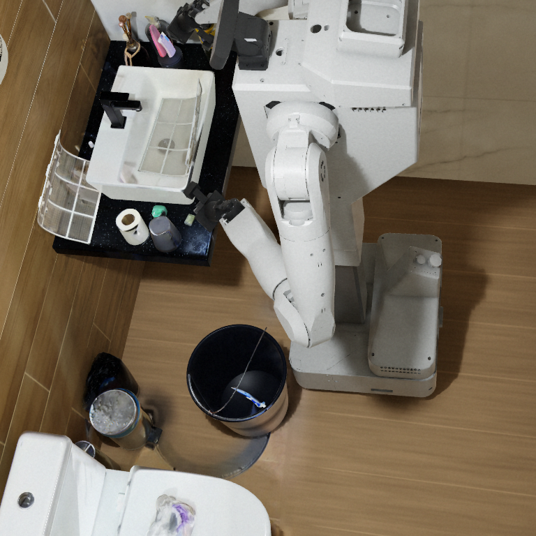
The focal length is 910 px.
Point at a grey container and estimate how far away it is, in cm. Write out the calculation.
Pixel: (167, 235)
Endpoints: (152, 240), (176, 228)
Span in pixels = sqrt((176 - 152)**2 + (240 - 228)**2) = 27 px
Actual span ~ 7.8 cm
Depth = focal length * actual span / span in pixels = 910 * 7.8 / 27 = 262.9 cm
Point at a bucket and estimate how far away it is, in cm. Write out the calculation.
Pixel: (240, 345)
Endpoints: (187, 382), (286, 378)
Span in pixels = sqrt((286 - 187)**2 + (382 - 378)**2) = 99 px
Actual span ~ 33.1 cm
Depth = focal length * actual span / span in pixels = 910 * 33.1 / 99 = 304.3 cm
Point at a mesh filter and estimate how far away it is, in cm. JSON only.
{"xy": [75, 210], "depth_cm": 279.7}
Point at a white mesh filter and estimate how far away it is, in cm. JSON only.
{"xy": [178, 152], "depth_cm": 282.3}
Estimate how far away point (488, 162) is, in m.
3.43
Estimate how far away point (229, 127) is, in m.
2.88
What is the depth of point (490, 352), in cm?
326.7
